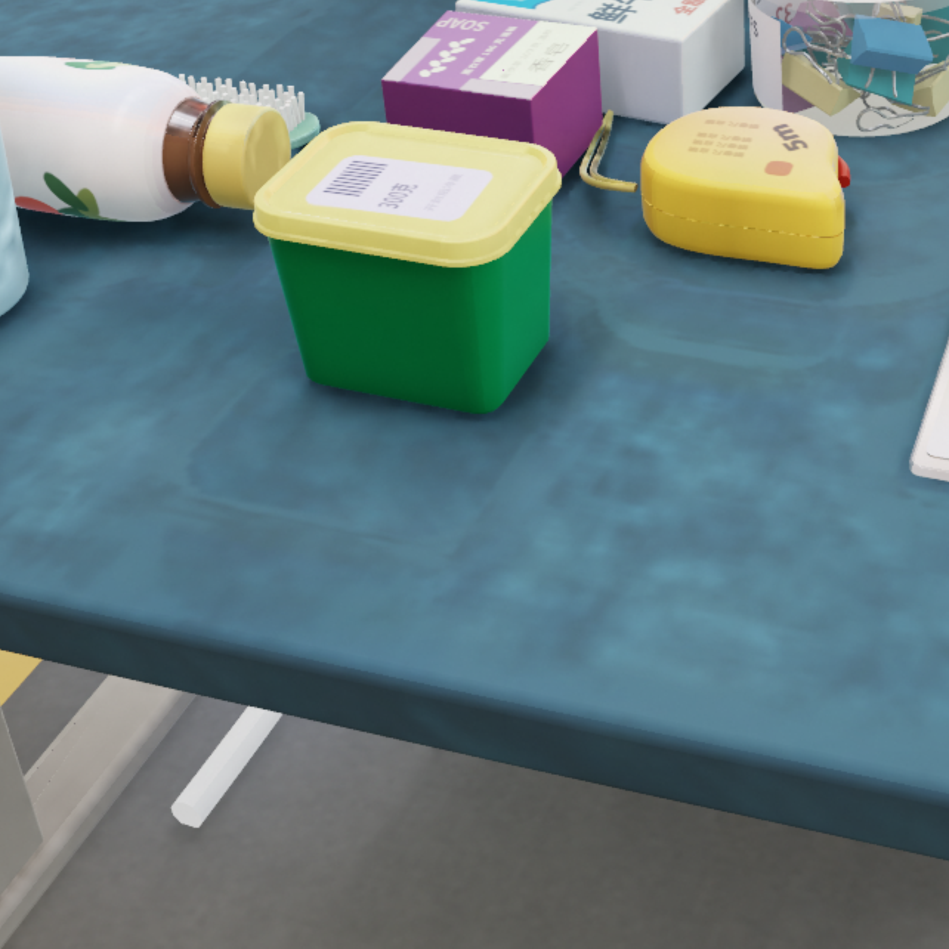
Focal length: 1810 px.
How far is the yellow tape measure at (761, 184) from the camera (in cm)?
66.9
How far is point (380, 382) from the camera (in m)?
0.59
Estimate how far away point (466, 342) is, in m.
0.57
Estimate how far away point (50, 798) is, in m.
1.40
